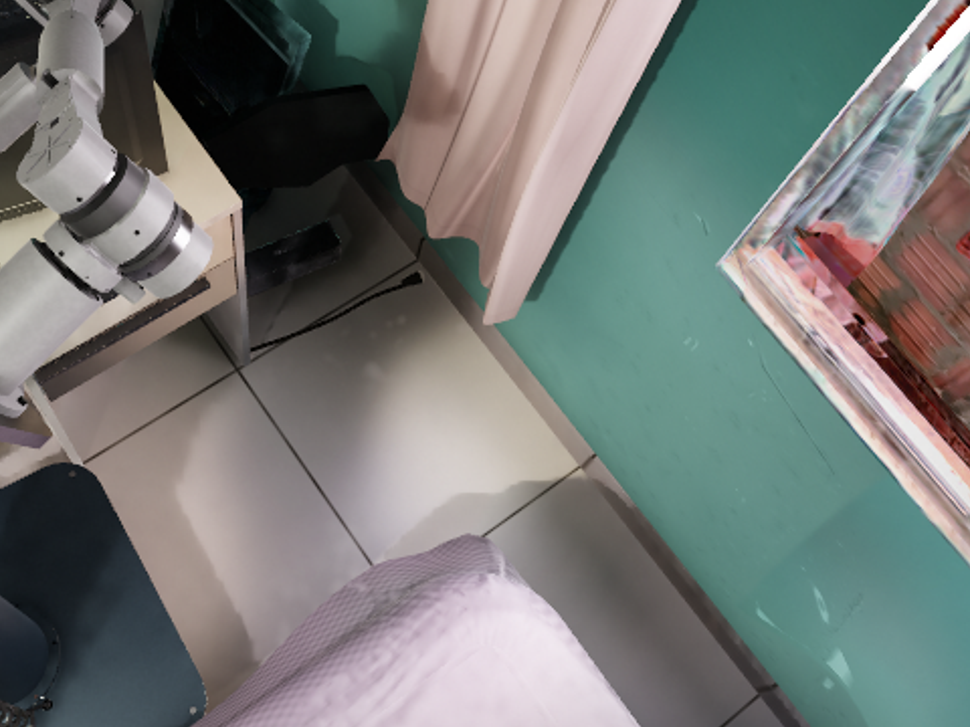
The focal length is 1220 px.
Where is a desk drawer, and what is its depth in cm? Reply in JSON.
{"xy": [126, 338], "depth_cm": 200.3}
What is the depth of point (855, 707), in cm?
212.2
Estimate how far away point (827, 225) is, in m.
1.815
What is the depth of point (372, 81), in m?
2.352
